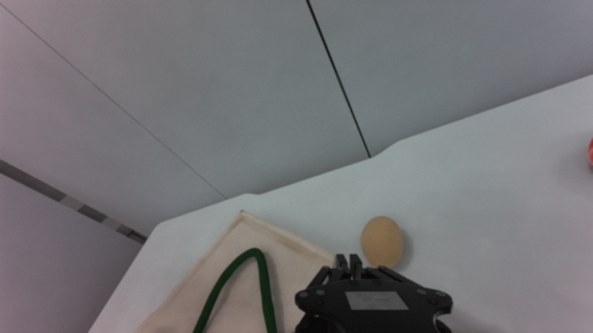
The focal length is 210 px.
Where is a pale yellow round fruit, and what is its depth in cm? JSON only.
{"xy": [376, 239], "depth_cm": 24.9}
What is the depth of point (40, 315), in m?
0.482
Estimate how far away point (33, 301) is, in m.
0.484
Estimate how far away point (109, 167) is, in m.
0.538
